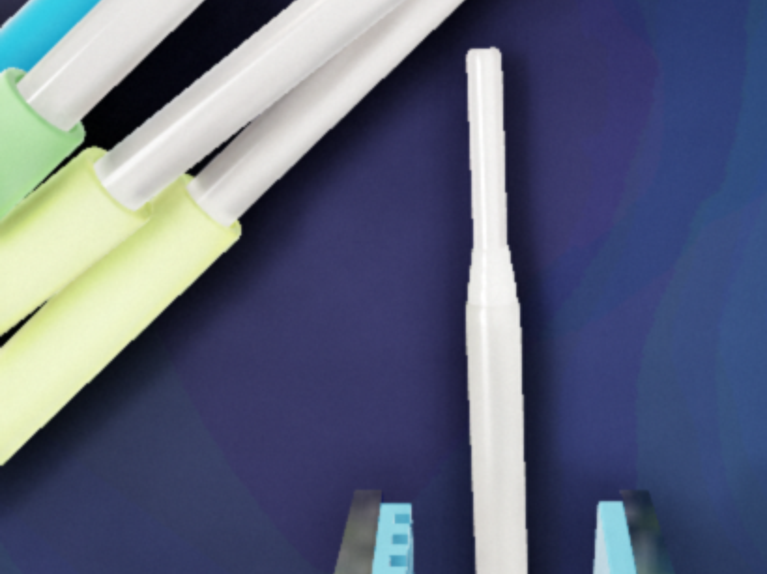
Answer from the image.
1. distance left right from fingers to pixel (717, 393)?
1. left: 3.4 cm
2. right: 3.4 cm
2. right: 3.4 cm
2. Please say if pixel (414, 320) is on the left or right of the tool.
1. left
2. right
1. left
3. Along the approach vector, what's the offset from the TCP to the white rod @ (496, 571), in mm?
15 mm
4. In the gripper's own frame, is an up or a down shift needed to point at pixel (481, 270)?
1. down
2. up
2. up
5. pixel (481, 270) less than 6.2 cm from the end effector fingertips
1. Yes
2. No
1. Yes
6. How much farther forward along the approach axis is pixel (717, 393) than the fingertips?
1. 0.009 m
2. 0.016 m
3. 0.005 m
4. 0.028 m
4. 0.028 m
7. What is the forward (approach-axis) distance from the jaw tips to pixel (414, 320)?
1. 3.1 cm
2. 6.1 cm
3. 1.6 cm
1. 3.1 cm
